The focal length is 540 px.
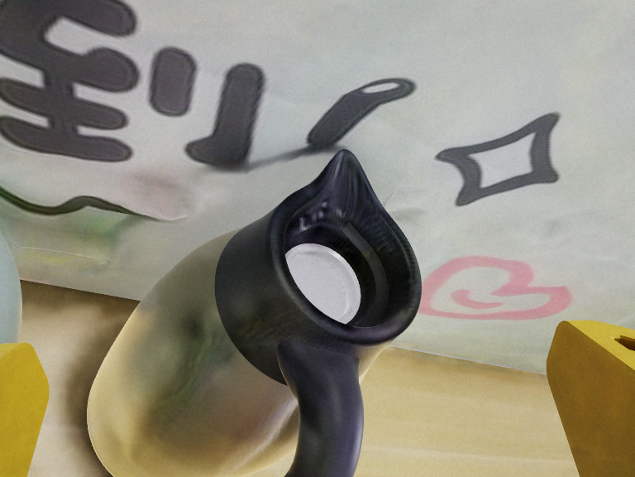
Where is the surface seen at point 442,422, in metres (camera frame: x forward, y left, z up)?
(0.543, -0.126, -0.184)

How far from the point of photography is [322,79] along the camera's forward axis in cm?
21.0

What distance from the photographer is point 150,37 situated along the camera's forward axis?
0.192 meters

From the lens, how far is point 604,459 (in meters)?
0.085

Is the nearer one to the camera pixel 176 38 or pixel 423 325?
pixel 176 38

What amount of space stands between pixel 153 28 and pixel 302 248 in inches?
4.48

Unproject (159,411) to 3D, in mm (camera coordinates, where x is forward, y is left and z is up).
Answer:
(271, 79, -87)

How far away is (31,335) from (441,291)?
305 mm

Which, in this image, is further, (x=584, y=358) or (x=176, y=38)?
(x=176, y=38)

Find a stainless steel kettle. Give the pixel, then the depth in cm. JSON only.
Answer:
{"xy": [221, 342], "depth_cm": 23.5}

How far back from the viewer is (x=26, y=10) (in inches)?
7.39

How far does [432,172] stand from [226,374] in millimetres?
142

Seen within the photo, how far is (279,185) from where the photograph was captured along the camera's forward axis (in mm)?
291

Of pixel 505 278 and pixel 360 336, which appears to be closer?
pixel 360 336

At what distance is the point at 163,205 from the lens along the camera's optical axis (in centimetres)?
26.9

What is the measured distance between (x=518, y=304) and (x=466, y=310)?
0.039 m

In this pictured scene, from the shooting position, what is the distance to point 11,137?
24.1 cm

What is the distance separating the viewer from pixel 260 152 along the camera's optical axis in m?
0.252
